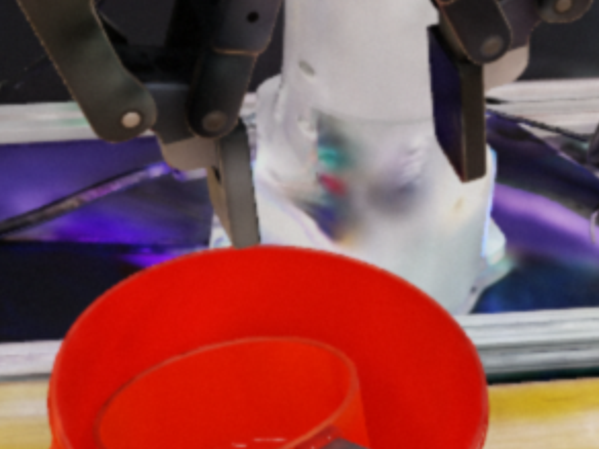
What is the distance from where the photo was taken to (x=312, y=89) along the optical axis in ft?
2.56

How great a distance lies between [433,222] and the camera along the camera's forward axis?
82.3cm

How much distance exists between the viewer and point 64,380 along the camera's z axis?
1.560 ft

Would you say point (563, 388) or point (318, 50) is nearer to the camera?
point (563, 388)

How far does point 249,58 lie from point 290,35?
464mm

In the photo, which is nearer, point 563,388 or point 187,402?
point 187,402

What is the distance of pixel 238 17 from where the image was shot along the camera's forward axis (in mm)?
311

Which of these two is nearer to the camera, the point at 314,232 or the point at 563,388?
the point at 563,388

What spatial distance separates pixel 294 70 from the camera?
0.79m

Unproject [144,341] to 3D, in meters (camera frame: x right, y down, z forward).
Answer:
(-0.054, 0.041, 0.517)

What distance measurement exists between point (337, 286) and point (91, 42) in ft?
0.75

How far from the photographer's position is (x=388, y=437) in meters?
0.53

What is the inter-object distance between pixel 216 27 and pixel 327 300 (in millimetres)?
225

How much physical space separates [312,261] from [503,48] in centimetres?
18.9

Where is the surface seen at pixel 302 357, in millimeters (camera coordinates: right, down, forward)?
(1, 47, 521)

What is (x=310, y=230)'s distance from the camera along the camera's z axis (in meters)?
0.82

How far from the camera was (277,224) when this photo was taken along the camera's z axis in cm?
83.5
